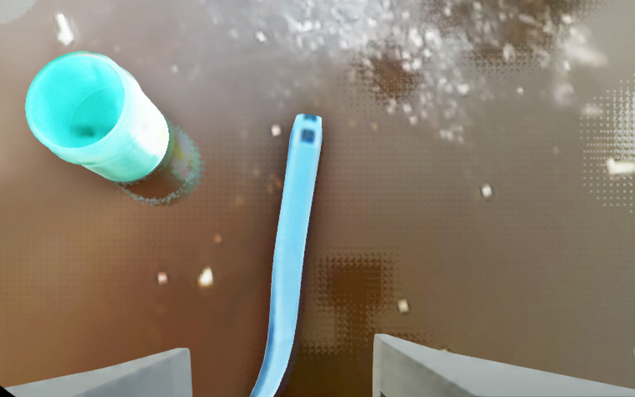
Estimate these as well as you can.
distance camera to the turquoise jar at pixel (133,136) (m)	0.20
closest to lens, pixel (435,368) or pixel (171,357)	pixel (435,368)
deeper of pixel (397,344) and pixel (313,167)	pixel (313,167)
